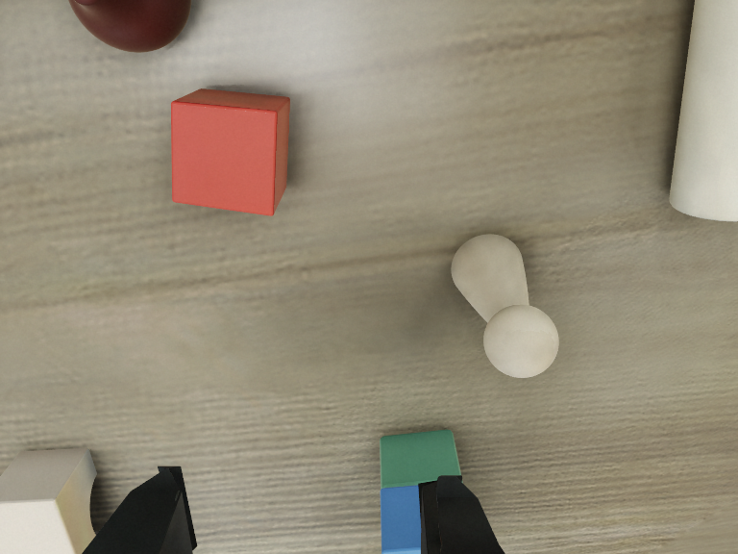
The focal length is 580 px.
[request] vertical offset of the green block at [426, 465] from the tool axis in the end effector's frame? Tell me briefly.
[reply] Shift 5.2 centimeters down.
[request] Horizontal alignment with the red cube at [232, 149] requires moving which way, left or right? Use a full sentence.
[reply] To center on the red cube at [232, 149], the arm must translate left.
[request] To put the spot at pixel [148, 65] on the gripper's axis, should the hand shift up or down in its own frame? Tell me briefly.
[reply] Go up.
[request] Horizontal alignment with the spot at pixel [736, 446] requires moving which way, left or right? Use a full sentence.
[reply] To center on the spot at pixel [736, 446], the arm must translate right.
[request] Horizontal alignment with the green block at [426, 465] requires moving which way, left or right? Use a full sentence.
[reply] To center on the green block at [426, 465], the arm must translate right.
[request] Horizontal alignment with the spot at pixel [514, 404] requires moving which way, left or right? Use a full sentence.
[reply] To center on the spot at pixel [514, 404], the arm must translate right.
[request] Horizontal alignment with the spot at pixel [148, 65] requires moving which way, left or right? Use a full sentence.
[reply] To center on the spot at pixel [148, 65], the arm must translate left.
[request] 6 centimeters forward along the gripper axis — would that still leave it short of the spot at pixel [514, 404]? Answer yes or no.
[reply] Yes
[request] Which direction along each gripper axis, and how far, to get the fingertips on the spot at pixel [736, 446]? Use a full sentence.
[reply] It's 16.6 centimeters right, 6.1 centimeters down and 9.0 centimeters forward in the gripper's frame.
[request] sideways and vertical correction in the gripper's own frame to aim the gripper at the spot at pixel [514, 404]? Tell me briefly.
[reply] Move 7.2 centimeters right and 4.0 centimeters down.
